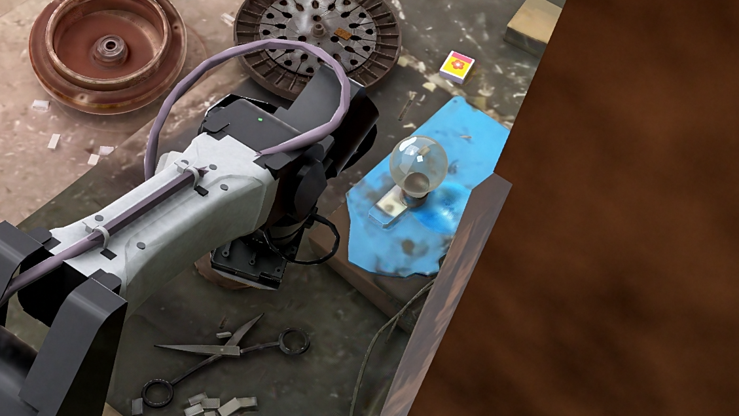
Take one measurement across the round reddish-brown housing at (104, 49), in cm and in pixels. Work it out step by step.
Real size ≈ 17.8 cm
Opposite edges: (28, 49), (186, 49)
Size in pixels = 186 − 28 = 158 px
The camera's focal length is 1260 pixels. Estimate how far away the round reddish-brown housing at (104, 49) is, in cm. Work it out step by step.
Distance = focal length × real size ÷ size in pixels = 1260 × 17.8 ÷ 158 = 141.9 cm
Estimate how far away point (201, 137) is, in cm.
83.8
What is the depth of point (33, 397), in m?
0.697
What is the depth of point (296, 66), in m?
1.363
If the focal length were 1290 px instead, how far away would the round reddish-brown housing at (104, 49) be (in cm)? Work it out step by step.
Distance = focal length × real size ÷ size in pixels = 1290 × 17.8 ÷ 158 = 145.3 cm
